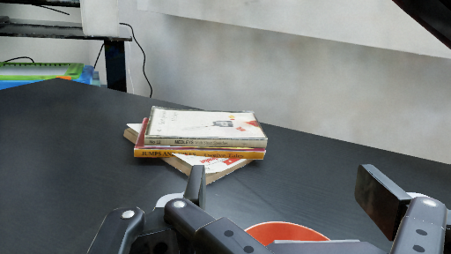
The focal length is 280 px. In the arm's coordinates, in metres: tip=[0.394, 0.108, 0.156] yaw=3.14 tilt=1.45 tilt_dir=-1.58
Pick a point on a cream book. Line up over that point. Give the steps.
Cream book: pixel (187, 131)
Where the gripper would land: below the picture
Offset right in the picture ≈ -0.077 m
Offset up in the picture ≈ 0.236 m
Picture right, in the arm's axes = (cos(yaw), sin(yaw)) = (cos(3.14), sin(3.14)) = (-1.000, 0.002)
Picture up, in the arm's axes = (-sin(yaw), cos(yaw)) = (-0.002, -1.000)
Move = offset right × picture right + offset up × picture up = -0.077 × (-1.000, 0.002) + 0.236 × (-0.002, -1.000) = (0.077, -0.236) m
New position = tip + move = (0.394, 0.108) + (0.077, -0.236) = (0.471, -0.128) m
Length of the move = √(0.077² + (-0.236)²) = 0.248 m
Lined up already (within 0.02 m)? 0.248 ≥ 0.02, so no
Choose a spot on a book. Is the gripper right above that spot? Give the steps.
Book: pixel (225, 166)
Where the gripper would land: below the picture
Offset right in the picture ≈ -0.019 m
Offset up in the picture ≈ 0.192 m
Picture right, in the arm's axes = (cos(yaw), sin(yaw)) = (cos(3.14), sin(3.14)) = (-1.000, 0.002)
Picture up, in the arm's axes = (-sin(yaw), cos(yaw)) = (-0.002, -1.000)
Move = offset right × picture right + offset up × picture up = -0.019 × (-1.000, 0.002) + 0.192 × (-0.002, -1.000) = (0.019, -0.192) m
New position = tip + move = (0.394, 0.108) + (0.019, -0.192) = (0.413, -0.084) m
Length of the move = √(0.019² + (-0.192)²) = 0.193 m
Lined up (within 0.02 m)? 0.193 ≥ 0.02, so no
